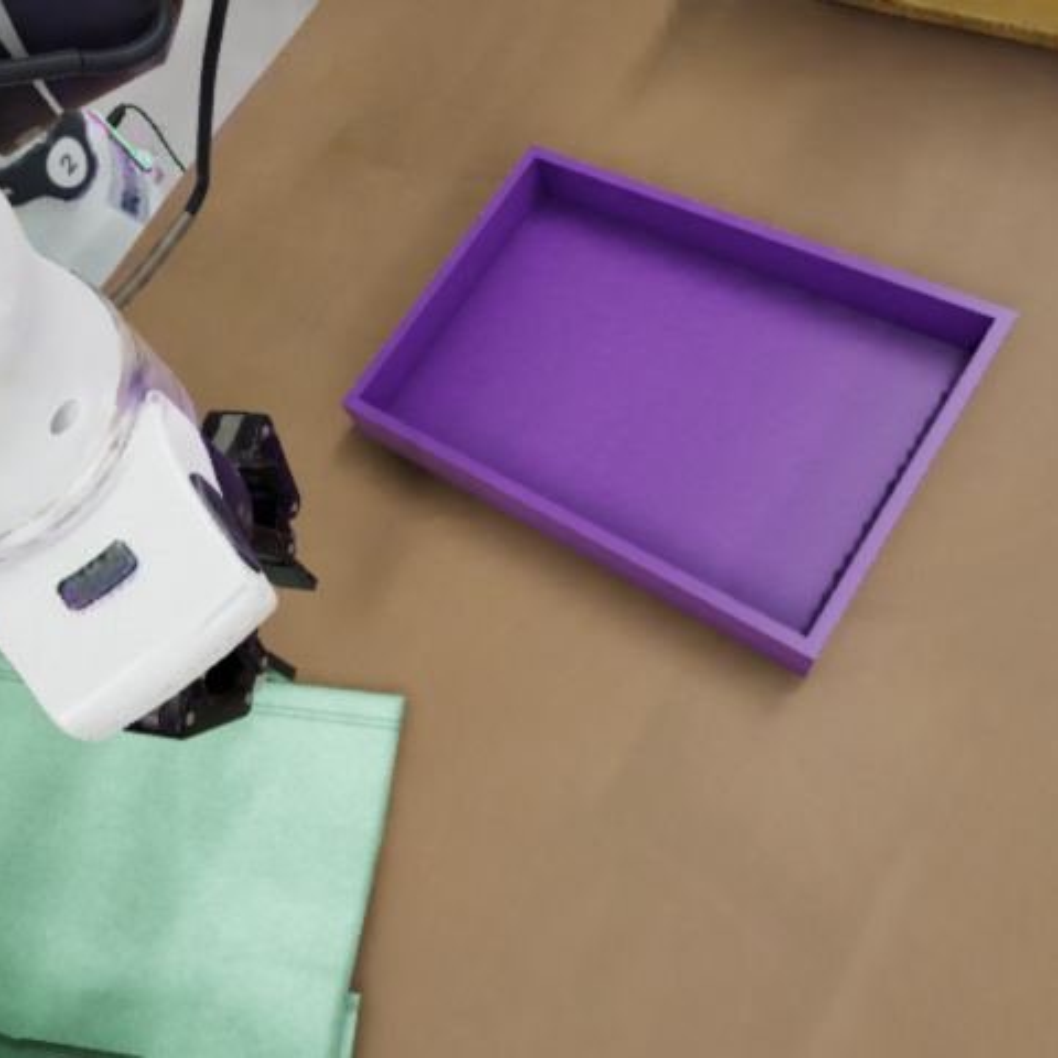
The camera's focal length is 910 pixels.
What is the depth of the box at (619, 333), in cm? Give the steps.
Physical size ≈ 30.1 cm
Edges: (457, 244), (912, 495)
Size in pixels = √((912 - 457)² + (495 - 244)²) = 520 px
Distance = focal length · physical size / size in pixels = 910 · 30.1 / 520 = 52.7 cm
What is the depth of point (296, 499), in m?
0.417
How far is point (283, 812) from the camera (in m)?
0.499
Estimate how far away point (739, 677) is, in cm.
46.9
